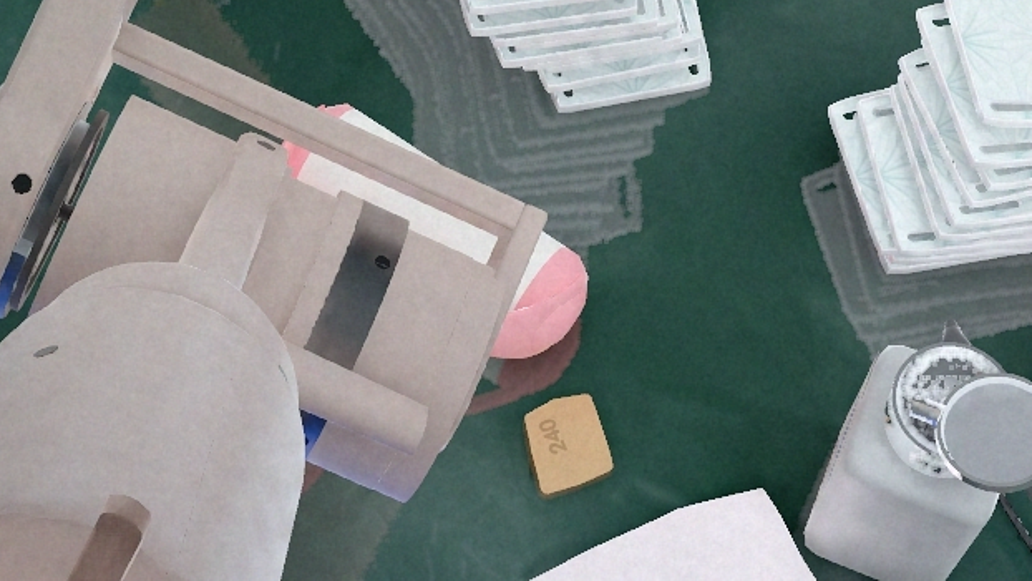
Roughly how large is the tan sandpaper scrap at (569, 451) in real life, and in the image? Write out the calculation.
Real size ~ 3.5 cm
Edge pixels: (554, 400), (579, 484)
Size in pixels = sqrt((579 - 554)**2 + (484 - 400)**2) = 88 px
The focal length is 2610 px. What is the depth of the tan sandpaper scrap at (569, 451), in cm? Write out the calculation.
Depth = focal length * real size / size in pixels = 2610 * 3.5 / 88 = 103.8 cm
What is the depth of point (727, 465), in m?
1.01
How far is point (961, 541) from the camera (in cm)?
91.4
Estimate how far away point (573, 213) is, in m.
1.05
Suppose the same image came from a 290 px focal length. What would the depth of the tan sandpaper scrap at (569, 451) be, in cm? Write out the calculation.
Depth = focal length * real size / size in pixels = 290 * 3.5 / 88 = 11.5 cm
